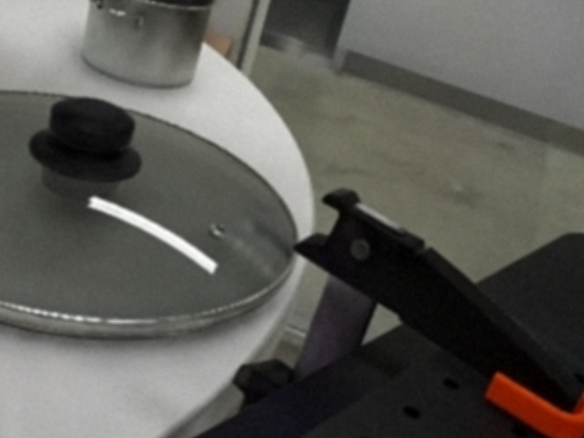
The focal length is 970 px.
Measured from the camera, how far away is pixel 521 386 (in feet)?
1.004

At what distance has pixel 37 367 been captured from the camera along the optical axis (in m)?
0.402

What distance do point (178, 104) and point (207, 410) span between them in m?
0.328

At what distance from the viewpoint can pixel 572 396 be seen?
0.981ft

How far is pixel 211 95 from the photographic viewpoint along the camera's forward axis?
731 millimetres

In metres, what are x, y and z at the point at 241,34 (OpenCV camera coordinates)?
(-0.086, -0.313, 1.614)

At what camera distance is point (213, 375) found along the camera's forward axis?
0.430 metres

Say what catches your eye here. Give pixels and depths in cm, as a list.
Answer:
- steel pot [146,35]: 68.3 cm

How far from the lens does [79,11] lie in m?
0.823

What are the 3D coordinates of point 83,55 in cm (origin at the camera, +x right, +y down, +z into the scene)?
(-15.7, -12.3, 71.5)

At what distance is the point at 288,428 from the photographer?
0.289 m

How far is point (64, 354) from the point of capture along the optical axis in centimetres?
41.3
